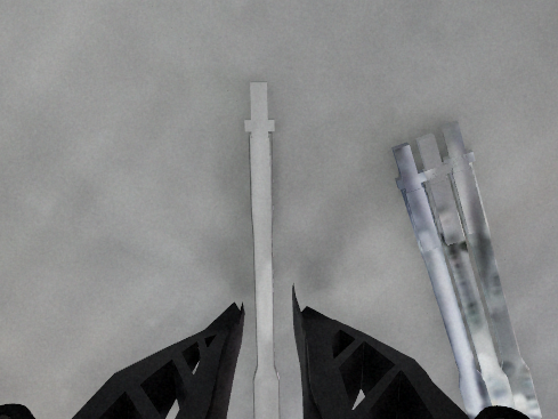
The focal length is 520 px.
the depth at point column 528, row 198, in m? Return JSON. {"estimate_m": 0.129}
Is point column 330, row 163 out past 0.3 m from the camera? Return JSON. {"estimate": false}
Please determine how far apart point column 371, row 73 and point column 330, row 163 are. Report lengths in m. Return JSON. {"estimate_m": 0.023}
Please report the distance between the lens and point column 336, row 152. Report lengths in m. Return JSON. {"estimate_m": 0.125}
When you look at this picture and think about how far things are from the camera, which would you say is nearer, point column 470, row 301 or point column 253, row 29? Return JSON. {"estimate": "point column 253, row 29"}
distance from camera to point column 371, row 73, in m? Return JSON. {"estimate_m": 0.118}
